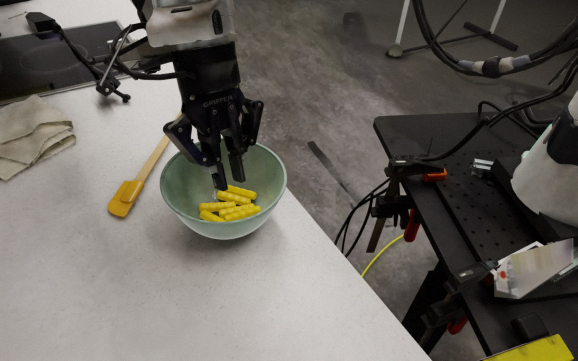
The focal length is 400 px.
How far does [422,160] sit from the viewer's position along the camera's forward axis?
682 millimetres

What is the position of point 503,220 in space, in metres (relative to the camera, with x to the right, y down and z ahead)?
(0.340, 0.064, 0.632)

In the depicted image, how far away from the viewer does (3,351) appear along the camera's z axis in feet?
1.439

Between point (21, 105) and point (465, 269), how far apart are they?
0.807 metres

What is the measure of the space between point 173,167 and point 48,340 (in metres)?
0.250

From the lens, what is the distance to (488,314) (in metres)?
0.528

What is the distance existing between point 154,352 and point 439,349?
1.201m

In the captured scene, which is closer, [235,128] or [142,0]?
[142,0]

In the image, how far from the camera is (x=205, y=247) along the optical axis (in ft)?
1.816

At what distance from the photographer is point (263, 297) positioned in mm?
503

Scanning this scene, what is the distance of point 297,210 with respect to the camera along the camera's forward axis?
2.006 ft

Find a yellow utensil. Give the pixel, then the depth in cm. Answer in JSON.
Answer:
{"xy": [120, 200], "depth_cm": 59.8}

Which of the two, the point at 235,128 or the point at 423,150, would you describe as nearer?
the point at 235,128

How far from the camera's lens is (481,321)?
0.520m

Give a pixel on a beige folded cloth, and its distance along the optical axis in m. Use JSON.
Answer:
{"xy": [36, 140], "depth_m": 0.676}

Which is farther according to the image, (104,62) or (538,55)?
(104,62)

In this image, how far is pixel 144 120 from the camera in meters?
0.756

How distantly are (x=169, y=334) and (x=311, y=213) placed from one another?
134.9 cm

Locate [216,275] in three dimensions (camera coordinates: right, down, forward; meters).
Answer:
(-0.094, 0.124, 0.522)
